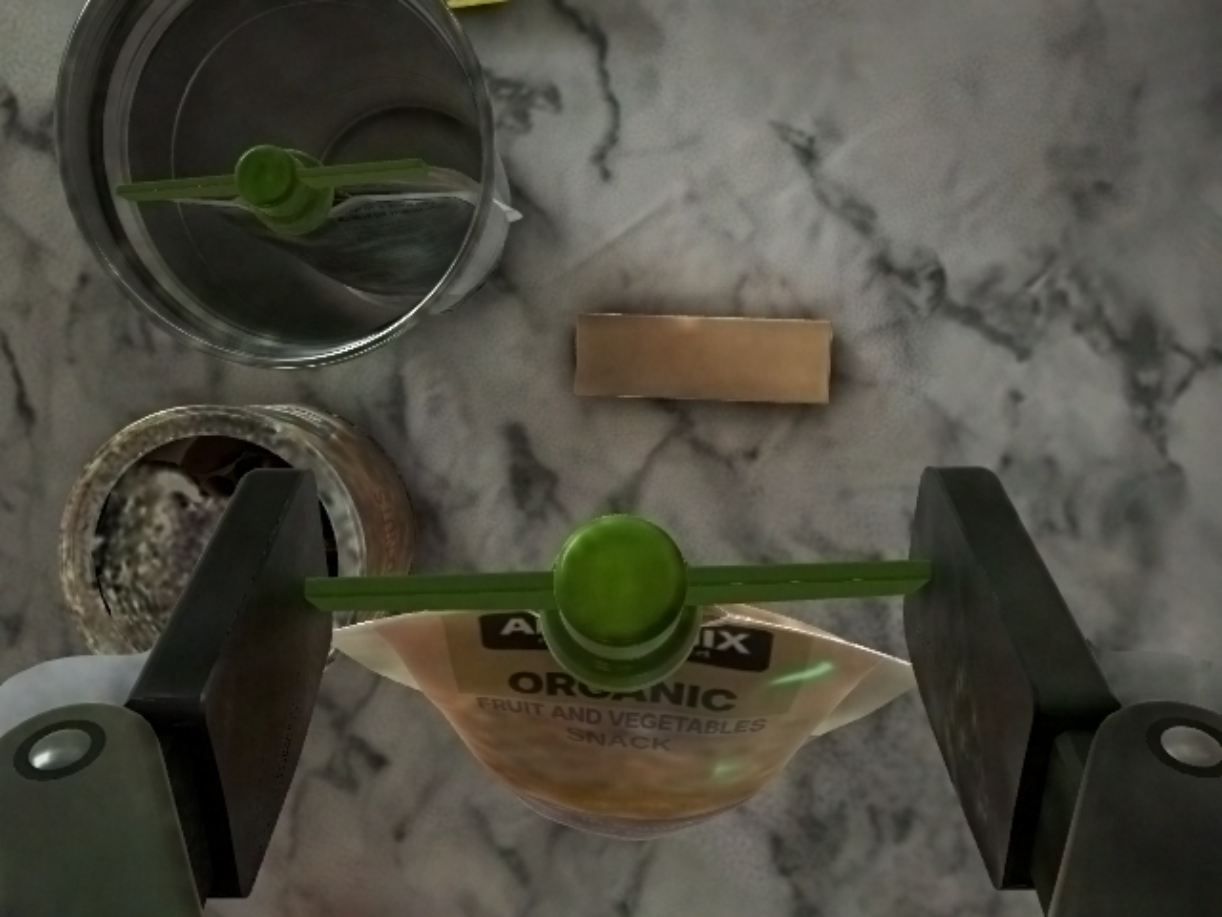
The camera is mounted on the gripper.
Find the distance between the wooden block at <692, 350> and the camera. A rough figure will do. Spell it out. Thirty-six centimetres.
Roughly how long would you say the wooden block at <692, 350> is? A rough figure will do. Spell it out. Eight centimetres.
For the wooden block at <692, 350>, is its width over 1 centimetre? Yes.
